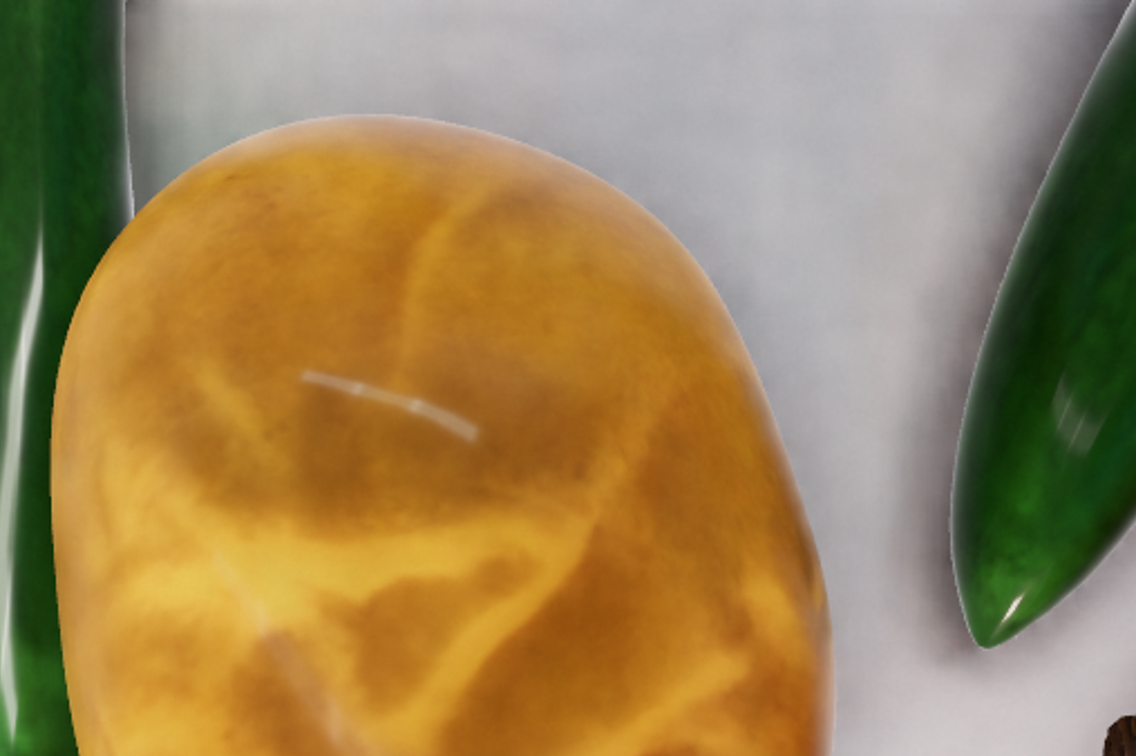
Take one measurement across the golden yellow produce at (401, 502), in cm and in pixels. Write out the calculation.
Physical size ≈ 6.0 cm
Opposite edges: (51, 500), (805, 505)
Size in pixels = √((805 − 51)² + (505 − 500)²) = 754 px
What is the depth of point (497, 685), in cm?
12.1
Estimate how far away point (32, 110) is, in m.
0.16
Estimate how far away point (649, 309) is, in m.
0.13
